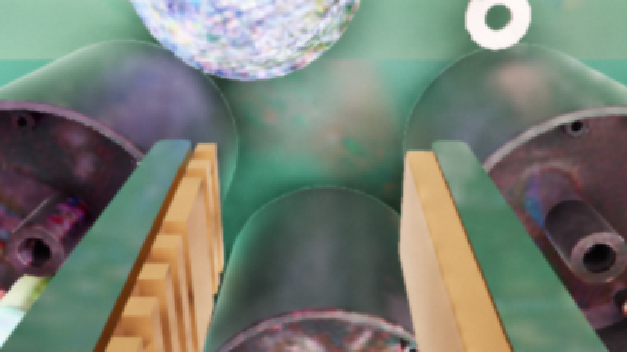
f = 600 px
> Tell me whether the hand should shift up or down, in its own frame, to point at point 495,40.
down
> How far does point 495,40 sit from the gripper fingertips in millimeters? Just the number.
125
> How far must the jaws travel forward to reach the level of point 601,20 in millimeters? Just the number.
142
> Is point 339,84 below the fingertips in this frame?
no
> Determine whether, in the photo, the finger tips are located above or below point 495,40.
below
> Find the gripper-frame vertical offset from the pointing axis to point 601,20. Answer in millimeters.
down 12
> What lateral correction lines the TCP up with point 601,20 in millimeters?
right 98
